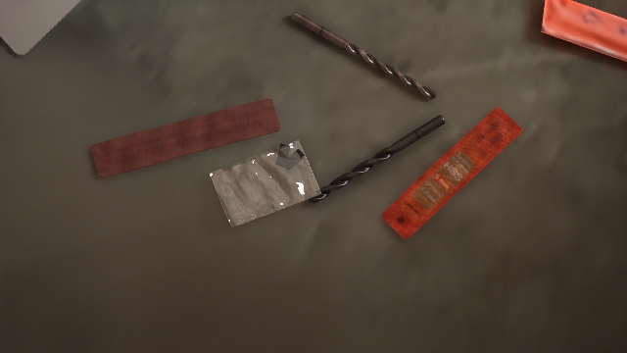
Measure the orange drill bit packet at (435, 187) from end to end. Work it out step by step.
True size ≈ 10.6 cm
Edges: (392, 228), (510, 117)
Size in pixels = √((510 - 392)² + (228 - 117)²) = 162 px
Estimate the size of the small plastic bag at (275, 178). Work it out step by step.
True size ≈ 6.0 cm
Edges: (220, 201), (309, 165)
Size in pixels = √((309 - 220)² + (201 - 165)²) = 96 px
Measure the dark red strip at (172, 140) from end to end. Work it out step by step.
True size ≈ 11.8 cm
Edges: (95, 161), (276, 113)
Size in pixels = √((276 - 95)² + (161 - 113)²) = 187 px
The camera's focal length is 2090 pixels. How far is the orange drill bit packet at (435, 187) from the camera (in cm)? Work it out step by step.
Distance = focal length · true size / size in pixels = 2090 · 10.6 / 162 = 136.8 cm
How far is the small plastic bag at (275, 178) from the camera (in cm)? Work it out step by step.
Distance = focal length · true size / size in pixels = 2090 · 6.0 / 96 = 130.6 cm
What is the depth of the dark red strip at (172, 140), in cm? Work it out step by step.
Distance = focal length · true size / size in pixels = 2090 · 11.8 / 187 = 131.9 cm
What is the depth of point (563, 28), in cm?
134.0
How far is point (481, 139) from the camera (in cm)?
131.7
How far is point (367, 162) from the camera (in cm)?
130.4
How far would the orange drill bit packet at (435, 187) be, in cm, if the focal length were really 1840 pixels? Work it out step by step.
Distance = focal length · true size / size in pixels = 1840 · 10.6 / 162 = 120.4 cm
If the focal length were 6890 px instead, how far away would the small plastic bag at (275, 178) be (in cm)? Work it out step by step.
Distance = focal length · true size / size in pixels = 6890 · 6.0 / 96 = 430.6 cm
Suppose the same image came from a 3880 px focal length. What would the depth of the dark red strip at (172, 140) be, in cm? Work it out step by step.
Distance = focal length · true size / size in pixels = 3880 · 11.8 / 187 = 244.8 cm
